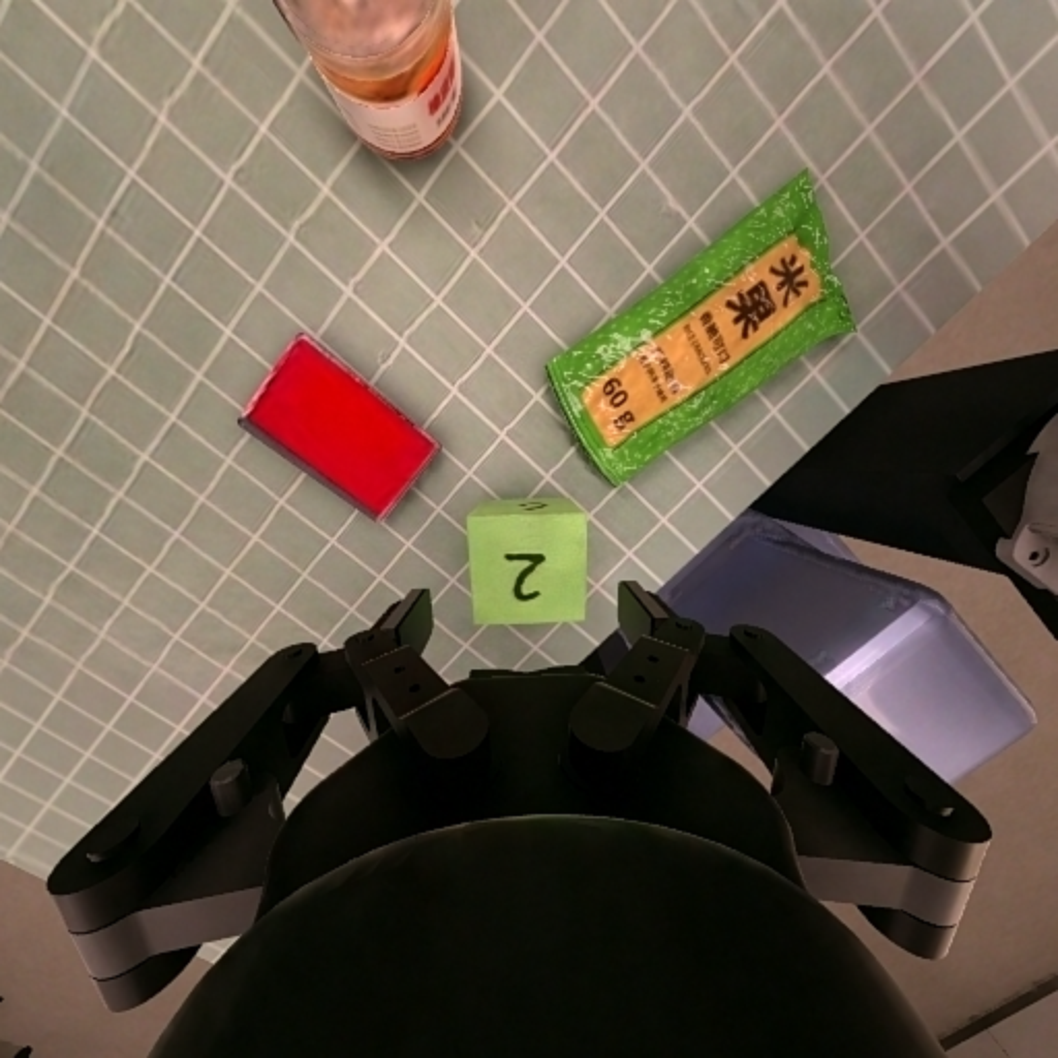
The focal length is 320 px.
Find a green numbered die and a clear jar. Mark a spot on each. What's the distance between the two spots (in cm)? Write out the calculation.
Green numbered die: pixel (534, 567), depth ≈ 19.6 cm
Clear jar: pixel (393, 127), depth ≈ 18.2 cm
Gap in the image plane ≈ 26.3 cm
Depth gap = 19.6 − 18.2 = 1.4 cm
Total distance = √(gap in the image plane² + depth gap²) = √(26.3² + 1.4²) = 26.3 cm
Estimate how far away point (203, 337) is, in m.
0.23
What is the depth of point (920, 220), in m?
0.22
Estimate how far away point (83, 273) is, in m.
0.22
